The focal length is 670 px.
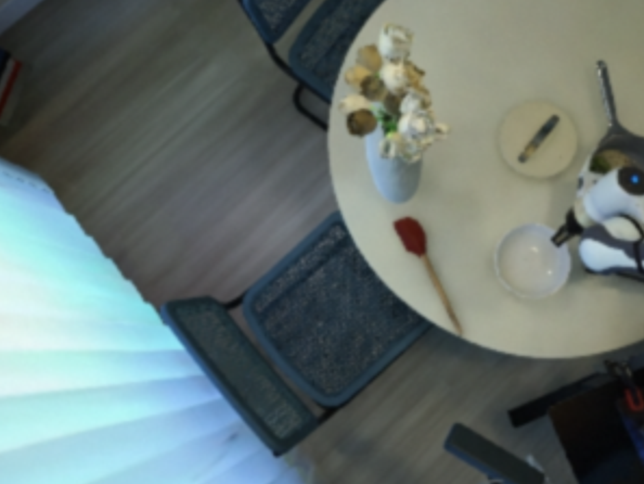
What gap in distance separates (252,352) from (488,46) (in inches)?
40.33

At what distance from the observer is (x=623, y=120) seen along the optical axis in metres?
1.647

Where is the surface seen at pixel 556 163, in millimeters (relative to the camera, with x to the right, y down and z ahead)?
(598, -199, 1636)

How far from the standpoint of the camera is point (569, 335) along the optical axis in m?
1.584

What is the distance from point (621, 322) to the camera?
61.86 inches

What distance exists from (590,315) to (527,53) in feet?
2.322

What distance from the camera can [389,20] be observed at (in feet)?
5.816

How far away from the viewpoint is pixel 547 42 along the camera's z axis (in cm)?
170.7

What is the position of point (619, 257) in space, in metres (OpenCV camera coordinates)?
(0.546, 0.029, 1.169)

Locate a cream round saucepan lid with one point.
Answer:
(547, 153)

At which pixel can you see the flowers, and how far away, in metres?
(408, 139), 1.076 metres

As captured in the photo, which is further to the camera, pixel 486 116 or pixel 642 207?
pixel 486 116

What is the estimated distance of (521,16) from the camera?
5.668 ft

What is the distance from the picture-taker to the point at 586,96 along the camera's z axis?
167.0 centimetres

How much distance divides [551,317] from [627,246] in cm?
48.6

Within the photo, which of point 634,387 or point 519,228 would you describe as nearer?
point 634,387

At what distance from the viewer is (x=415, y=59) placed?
5.728 ft

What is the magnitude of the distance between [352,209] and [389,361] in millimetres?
498

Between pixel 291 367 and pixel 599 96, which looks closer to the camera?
pixel 599 96

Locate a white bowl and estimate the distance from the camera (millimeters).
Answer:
[525, 261], 1580 millimeters
